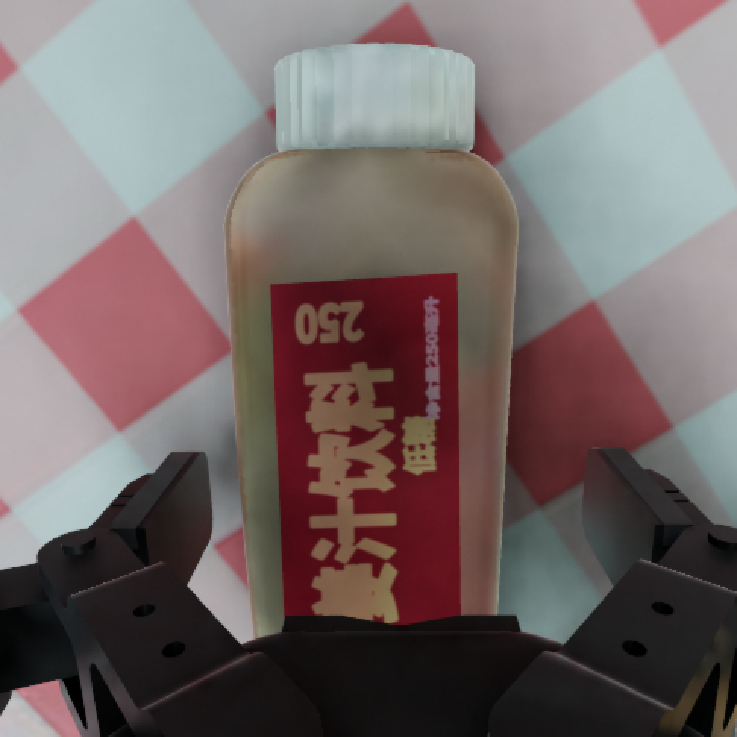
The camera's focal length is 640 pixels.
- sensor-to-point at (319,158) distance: 11.6 centimeters
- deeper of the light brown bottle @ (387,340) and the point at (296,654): The light brown bottle @ (387,340)
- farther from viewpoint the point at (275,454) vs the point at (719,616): The point at (275,454)
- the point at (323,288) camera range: 12.1 centimeters
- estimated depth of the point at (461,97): 11.7 centimeters
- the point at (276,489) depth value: 13.3 centimeters
